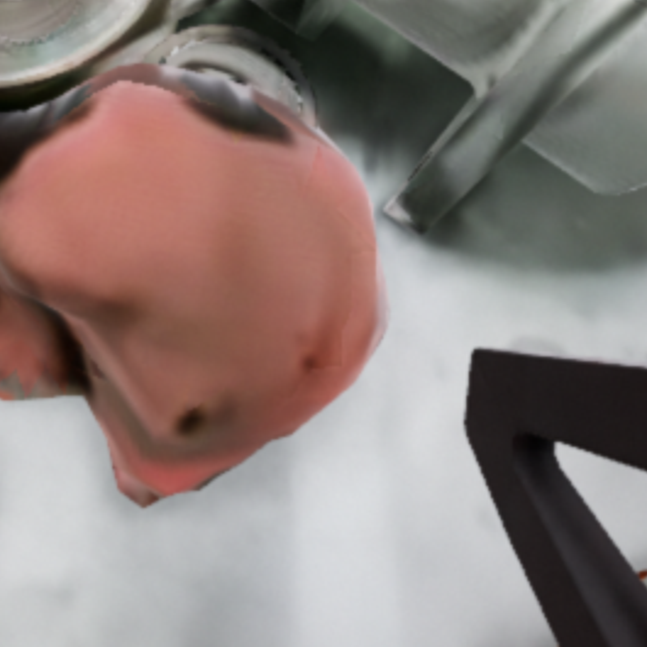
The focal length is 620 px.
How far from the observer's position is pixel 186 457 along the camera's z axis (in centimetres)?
12.3

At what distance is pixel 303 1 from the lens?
5.52 inches

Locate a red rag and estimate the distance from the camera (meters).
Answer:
(189, 355), 0.108 meters

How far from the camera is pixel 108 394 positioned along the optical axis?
0.138 m

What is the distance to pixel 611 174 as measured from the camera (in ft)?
0.458

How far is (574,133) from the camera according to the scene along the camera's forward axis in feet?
0.438

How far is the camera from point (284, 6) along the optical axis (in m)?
0.146

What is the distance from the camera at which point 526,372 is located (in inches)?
3.42

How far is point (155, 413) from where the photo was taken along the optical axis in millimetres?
113
